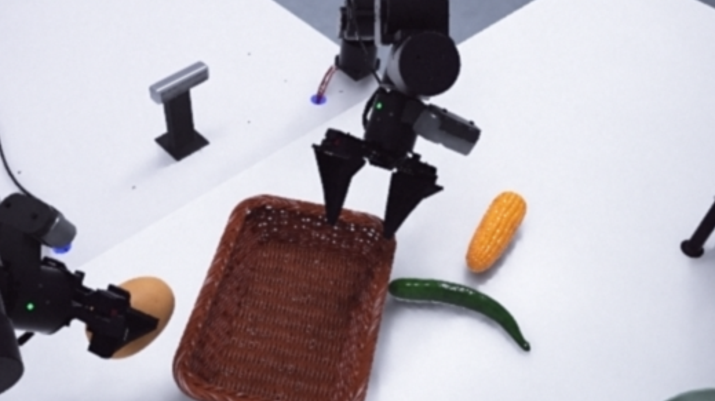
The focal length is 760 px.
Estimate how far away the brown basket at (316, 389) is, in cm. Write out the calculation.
True size ≈ 20.6 cm
Edge pixels: (199, 291), (379, 328)
Apparent size = √((379 - 199)² + (328 - 291)²) = 184 px
Depth = focal length · true size / apparent size = 760 · 20.6 / 184 = 85.1 cm
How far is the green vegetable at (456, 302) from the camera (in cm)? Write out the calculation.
True size ≈ 15.5 cm
Edge pixels: (397, 278), (519, 328)
Apparent size = √((519 - 397)² + (328 - 278)²) = 132 px
Depth = focal length · true size / apparent size = 760 · 15.5 / 132 = 89.2 cm
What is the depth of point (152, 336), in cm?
72.9
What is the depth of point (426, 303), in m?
0.942
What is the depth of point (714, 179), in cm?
109.6
